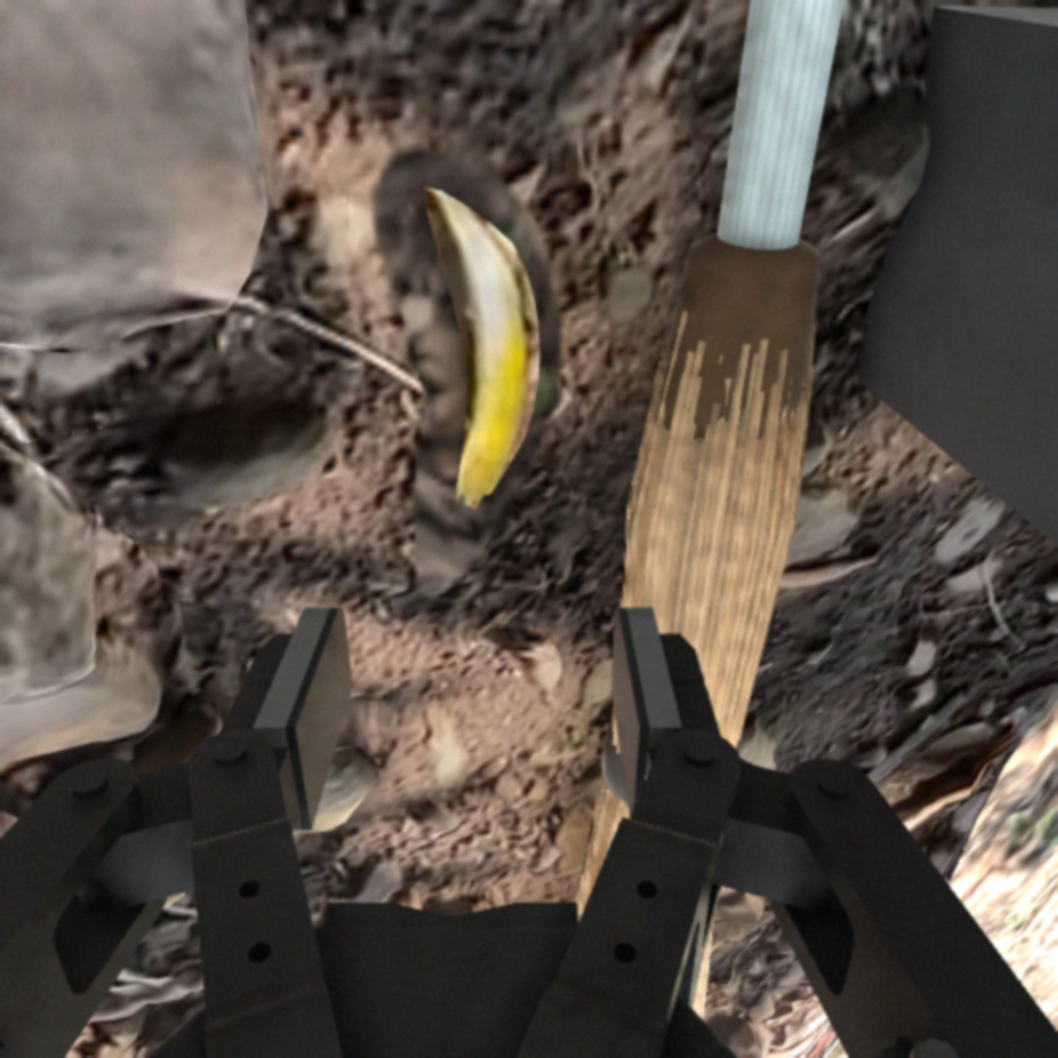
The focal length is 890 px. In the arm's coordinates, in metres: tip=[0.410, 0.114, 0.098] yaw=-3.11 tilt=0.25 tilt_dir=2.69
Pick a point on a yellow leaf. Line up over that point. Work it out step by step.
Yellow leaf: pixel (505, 300)
Spot straight below the gripper: (390, 321)
Error right in the picture: about 0.039 m
Error up in the picture: about 0.009 m
Picture right, in the arm's axes = (cos(yaw), sin(yaw)) = (cos(-3.11), sin(-3.11)) = (-1.000, -0.032)
Picture up, in the arm's axes = (-sin(yaw), cos(yaw)) = (0.032, -1.000)
Move = error right * picture right + error up * picture up = 0.039 * (-1.000, -0.032) + 0.009 * (0.032, -1.000) = (-0.039, -0.010) m
Target = tip + move = (0.410, 0.114) + (-0.039, -0.010) = (0.371, 0.104) m
Distance to move = sqrt((-0.039)^2 + (-0.010)^2) = 0.040 m
Lined up already (within 0.02 m)? 0.040 >= 0.02, so no
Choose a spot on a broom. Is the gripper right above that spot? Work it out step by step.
Broom: pixel (678, 566)
Spot straight below the gripper: (390, 321)
Error right in the picture: about 0.090 m
Error up in the picture: about -0.074 m
Picture right, in the arm's axes = (cos(yaw), sin(yaw)) = (cos(-3.11), sin(-3.11)) = (-1.000, -0.032)
Picture up, in the arm's axes = (-sin(yaw), cos(yaw)) = (0.032, -1.000)
Move = error right * picture right + error up * picture up = 0.090 * (-1.000, -0.032) + (-0.074) * (0.032, -1.000) = (-0.092, 0.071) m
Target = tip + move = (0.410, 0.114) + (-0.092, 0.071) = (0.318, 0.185) m
Distance to move = sqrt((-0.092)^2 + 0.071^2) = 0.116 m
Lined up (within 0.02 m)? 0.116 >= 0.02, so no
